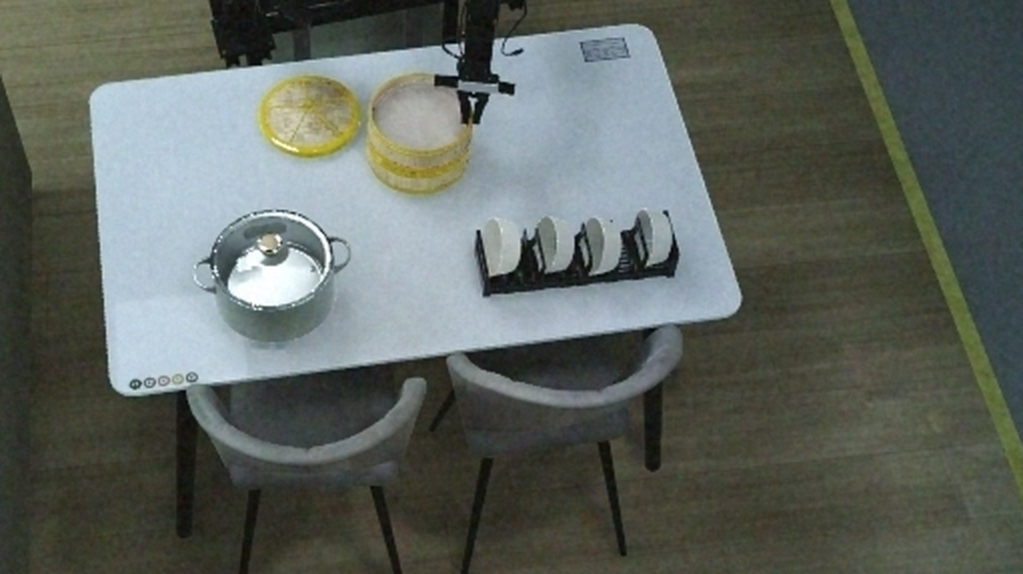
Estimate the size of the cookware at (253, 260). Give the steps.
Physical size ≈ 23.4 cm
Opposite edges: (210, 260), (334, 260)
Size in the image = 334 - 210 = 124 px
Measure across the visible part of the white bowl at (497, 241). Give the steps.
Physical size ≈ 10.2 cm
Opposite edges: (501, 220), (501, 273)
Size in the image = 273 - 220 = 53 px
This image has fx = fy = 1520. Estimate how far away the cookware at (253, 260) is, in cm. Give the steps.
Depth = focal length × physical size / size in the image = 1520 × 23.4 / 124 = 286.8 cm
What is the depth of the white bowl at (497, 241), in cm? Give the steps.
Depth = focal length × physical size / size in the image = 1520 × 10.2 / 53 = 292.5 cm
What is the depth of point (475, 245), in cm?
302.5
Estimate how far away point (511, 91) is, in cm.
301.3
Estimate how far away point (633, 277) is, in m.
3.013
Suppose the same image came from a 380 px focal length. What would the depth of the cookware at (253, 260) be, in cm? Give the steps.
Depth = focal length × physical size / size in the image = 380 × 23.4 / 124 = 71.7 cm
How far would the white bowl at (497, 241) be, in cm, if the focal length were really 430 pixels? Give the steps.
Depth = focal length × physical size / size in the image = 430 × 10.2 / 53 = 82.8 cm
